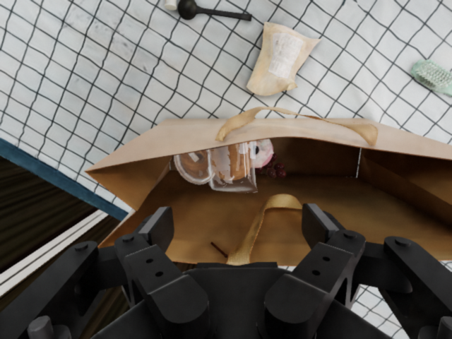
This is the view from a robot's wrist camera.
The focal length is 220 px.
Prompt: The black spoon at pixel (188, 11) sits on which side of the fingers, left or right? Answer in JSON.
Response: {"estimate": "left"}

Prompt: How far would my fingertips travel in a straight line to get to the spot at pixel (323, 205)? Report lengths in millimetres. Answer in JSON.
Response: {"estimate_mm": 246}

Prompt: How far must the jaws travel forward to reach the level of the black spoon? Report lengths in millimetres. Answer in JSON.
Response: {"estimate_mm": 312}

Prompt: Is the spot at pixel (410, 170) on the left or right of the gripper as seen in the photo? Answer in JSON.
Response: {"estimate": "right"}

Prompt: How much does the wrist need to advance for the fingertips to be even with the spot at pixel (233, 29)? Report lengths in millimetres. Answer in JSON.
Response: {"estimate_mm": 321}

